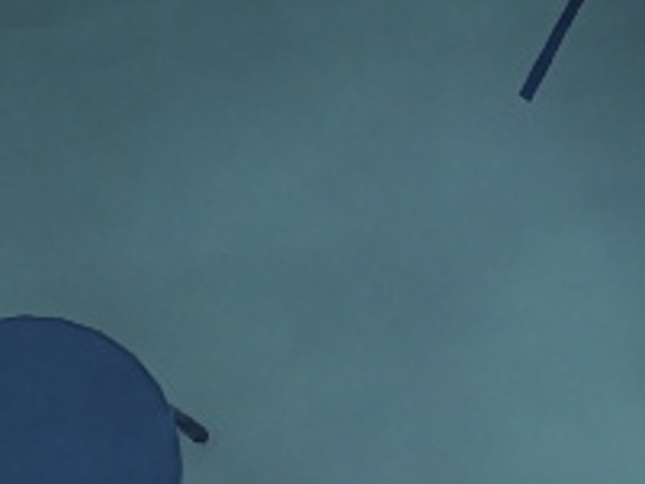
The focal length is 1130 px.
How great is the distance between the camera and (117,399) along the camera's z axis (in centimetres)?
97.2

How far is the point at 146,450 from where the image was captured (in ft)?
3.111

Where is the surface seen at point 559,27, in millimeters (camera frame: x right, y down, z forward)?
(294, -278, 1562)

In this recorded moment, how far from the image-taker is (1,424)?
3.151 ft

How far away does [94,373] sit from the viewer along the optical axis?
3.228 ft

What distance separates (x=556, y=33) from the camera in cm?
157.1

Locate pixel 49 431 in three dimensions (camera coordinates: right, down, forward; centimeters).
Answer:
(-23.4, 16.4, 95.7)

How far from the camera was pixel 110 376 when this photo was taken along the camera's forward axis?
982mm

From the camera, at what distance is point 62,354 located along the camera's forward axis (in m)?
0.994

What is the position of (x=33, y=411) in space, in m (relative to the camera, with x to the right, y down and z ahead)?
(-0.251, 0.149, 0.966)

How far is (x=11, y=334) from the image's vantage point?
1.004 m

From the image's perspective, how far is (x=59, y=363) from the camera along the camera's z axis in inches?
38.94
